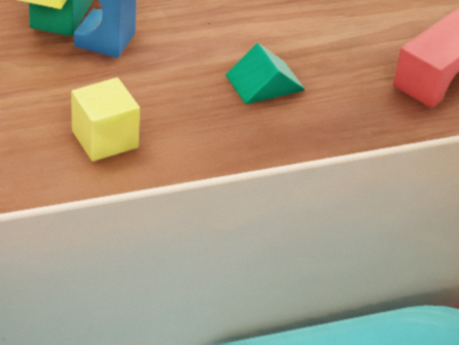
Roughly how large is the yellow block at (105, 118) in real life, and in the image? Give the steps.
Actual size ≈ 4.0 cm
Opposite edges: (95, 83), (116, 154)
Size in pixels = √((116 − 95)² + (154 − 83)²) = 74 px
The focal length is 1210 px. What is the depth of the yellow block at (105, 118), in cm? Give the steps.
Depth = focal length × actual size ÷ size in pixels = 1210 × 4.0 ÷ 74 = 65.4 cm
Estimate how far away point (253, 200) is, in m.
0.442
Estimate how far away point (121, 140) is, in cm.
66.1
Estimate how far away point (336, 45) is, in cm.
75.3
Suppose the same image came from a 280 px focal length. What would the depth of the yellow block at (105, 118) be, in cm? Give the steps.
Depth = focal length × actual size ÷ size in pixels = 280 × 4.0 ÷ 74 = 15.1 cm
